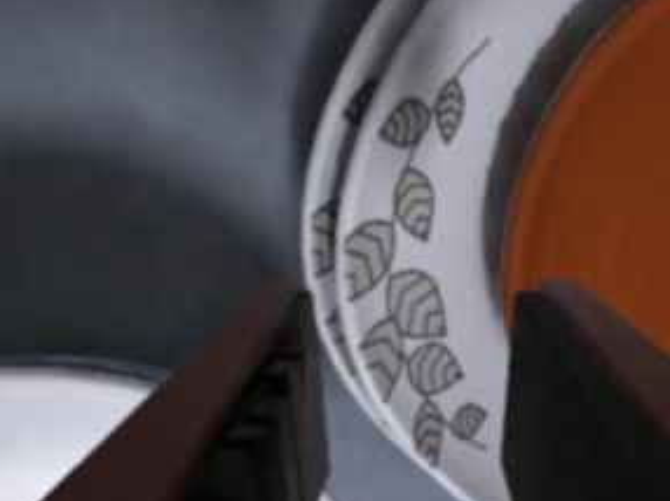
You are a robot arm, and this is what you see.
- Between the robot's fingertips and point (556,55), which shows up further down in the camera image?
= the robot's fingertips
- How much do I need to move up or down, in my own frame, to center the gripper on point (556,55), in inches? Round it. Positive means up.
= 2
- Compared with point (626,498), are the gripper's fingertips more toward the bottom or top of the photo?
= top
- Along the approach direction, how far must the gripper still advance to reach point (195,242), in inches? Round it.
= 3
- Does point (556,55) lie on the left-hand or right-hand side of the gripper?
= right
